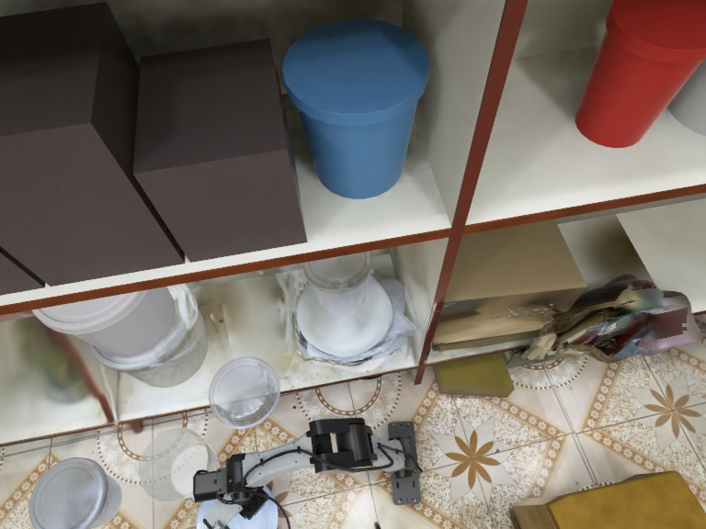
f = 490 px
The distance from the camera to pixel x=584, y=140 is 0.777 m.
The distance from the camera to pixel x=660, y=241 is 1.386 m.
The distance from the camera to pixel x=315, y=69 is 0.600 m.
The distance from the camera to pixel x=502, y=205 is 0.720 m.
